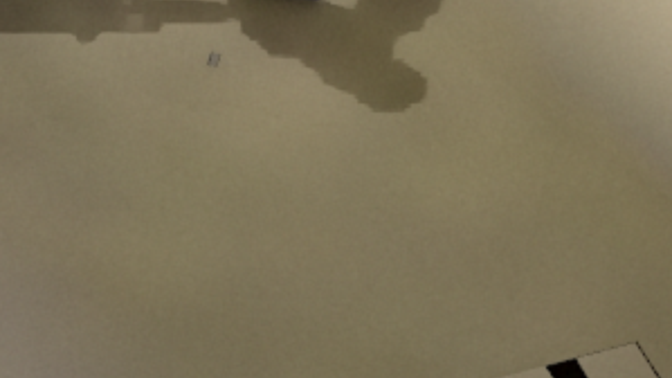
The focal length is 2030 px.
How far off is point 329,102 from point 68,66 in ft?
0.86

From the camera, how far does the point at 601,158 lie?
6.440 feet

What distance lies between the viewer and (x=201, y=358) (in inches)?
69.38

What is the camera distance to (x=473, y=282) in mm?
1838

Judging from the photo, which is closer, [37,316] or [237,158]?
[37,316]

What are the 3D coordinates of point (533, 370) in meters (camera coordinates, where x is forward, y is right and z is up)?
(1.762, 0.172, -0.157)

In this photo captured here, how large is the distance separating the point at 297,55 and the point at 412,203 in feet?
0.78

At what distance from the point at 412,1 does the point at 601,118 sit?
0.26 m

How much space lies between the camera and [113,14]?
2.10 meters

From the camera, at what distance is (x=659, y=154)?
197.0cm

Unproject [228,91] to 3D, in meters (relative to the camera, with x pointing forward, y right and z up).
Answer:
(2.016, -0.107, 0.097)

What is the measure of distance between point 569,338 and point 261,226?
305 millimetres

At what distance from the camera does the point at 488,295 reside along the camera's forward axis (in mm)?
1826

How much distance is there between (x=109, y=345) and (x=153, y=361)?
4.3 cm

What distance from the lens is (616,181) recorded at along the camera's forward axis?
194.1cm

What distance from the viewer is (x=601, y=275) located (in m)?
1.85

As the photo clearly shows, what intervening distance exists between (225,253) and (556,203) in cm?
31.7

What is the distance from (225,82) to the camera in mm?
2026

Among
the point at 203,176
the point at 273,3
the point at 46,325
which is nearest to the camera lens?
the point at 46,325

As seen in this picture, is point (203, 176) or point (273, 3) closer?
point (203, 176)

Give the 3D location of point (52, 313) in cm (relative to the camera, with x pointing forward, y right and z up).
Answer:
(179.5, -24.7, -10.9)

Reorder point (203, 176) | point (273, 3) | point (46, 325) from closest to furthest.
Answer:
1. point (46, 325)
2. point (203, 176)
3. point (273, 3)

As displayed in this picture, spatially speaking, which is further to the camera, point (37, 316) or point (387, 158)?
point (387, 158)
